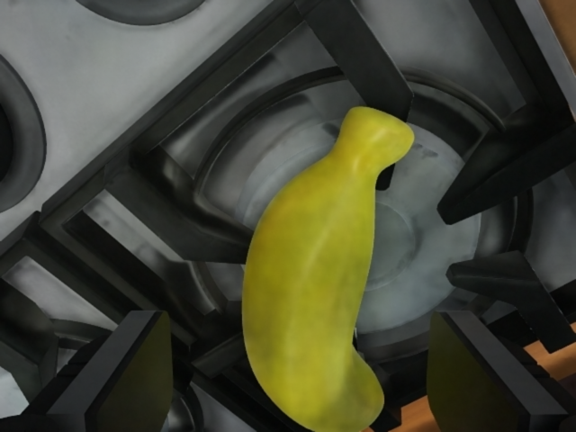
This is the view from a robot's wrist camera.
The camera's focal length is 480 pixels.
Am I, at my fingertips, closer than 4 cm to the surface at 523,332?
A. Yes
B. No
B. No
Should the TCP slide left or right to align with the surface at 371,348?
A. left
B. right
B. right
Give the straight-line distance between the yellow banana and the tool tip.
1.2 cm
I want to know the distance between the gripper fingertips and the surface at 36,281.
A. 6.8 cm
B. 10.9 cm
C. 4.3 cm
B. 10.9 cm
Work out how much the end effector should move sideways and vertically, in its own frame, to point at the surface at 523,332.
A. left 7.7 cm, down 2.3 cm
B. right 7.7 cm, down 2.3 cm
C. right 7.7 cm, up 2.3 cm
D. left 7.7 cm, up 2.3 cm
B. right 7.7 cm, down 2.3 cm
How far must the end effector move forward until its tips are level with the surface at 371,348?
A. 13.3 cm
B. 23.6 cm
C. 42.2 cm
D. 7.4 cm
D. 7.4 cm
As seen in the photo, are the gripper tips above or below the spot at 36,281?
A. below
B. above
A. below
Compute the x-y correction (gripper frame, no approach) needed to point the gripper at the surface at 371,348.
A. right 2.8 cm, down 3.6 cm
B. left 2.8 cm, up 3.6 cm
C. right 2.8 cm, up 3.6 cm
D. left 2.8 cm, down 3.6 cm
A. right 2.8 cm, down 3.6 cm
